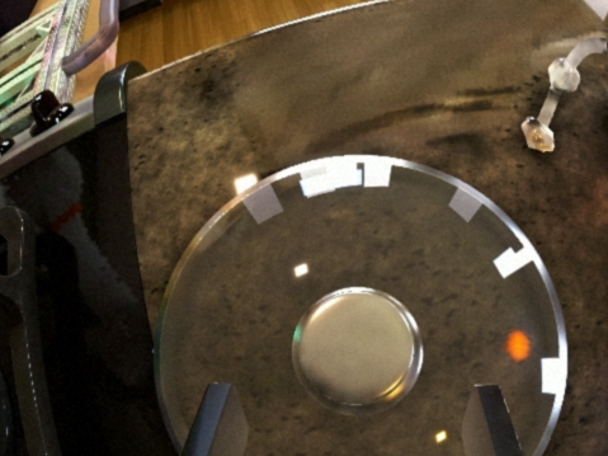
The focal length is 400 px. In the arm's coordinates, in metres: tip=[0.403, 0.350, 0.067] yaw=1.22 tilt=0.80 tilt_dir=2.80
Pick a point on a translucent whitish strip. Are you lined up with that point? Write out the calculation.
Translucent whitish strip: at (565, 73)
Going straight down, the gripper lands at: (354, 393)
Error right in the picture ≈ 0.124 m
Error up in the picture ≈ 0.167 m
Picture right, in the arm's axes = (cos(yaw), sin(yaw)) = (cos(1.22), sin(1.22)) = (0.344, 0.939)
Picture up, in the arm's axes = (-sin(yaw), cos(yaw)) = (-0.939, 0.344)
Move = error right · picture right + error up · picture up = 0.124 · (0.344, 0.939) + 0.167 · (-0.939, 0.344) = (-0.114, 0.174) m
Target = tip + move = (0.403, 0.350) + (-0.114, 0.174) = (0.289, 0.524) m
Length of the move = √((-0.114)² + 0.174²) = 0.208 m
Lined up (within 0.02 m)? 0.208 ≥ 0.02, so no
